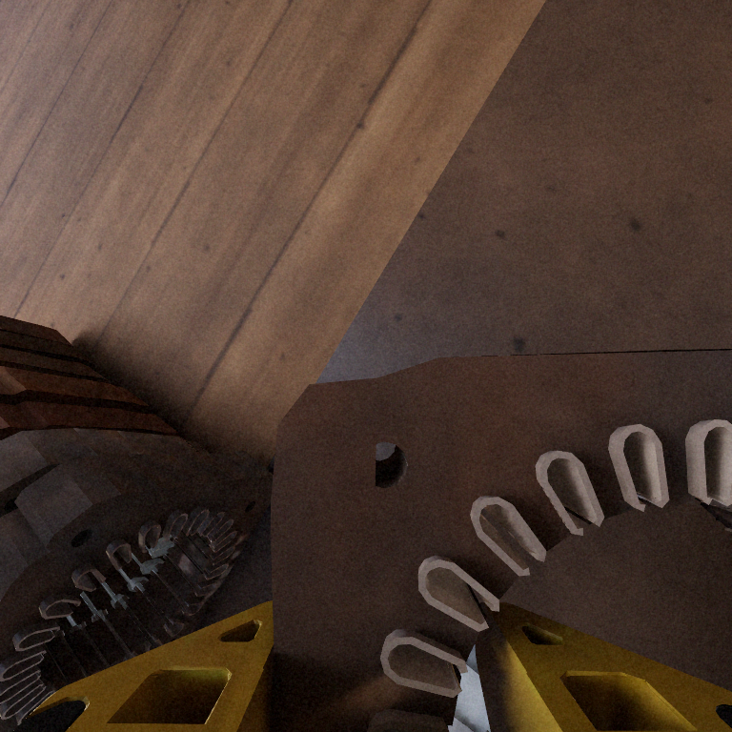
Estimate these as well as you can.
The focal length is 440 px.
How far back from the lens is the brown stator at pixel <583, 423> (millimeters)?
~66 mm.
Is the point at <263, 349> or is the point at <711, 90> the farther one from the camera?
The point at <263, 349>.
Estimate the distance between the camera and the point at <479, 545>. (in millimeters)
~65 mm.
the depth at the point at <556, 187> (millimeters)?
~209 mm.
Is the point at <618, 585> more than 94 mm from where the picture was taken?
Yes.
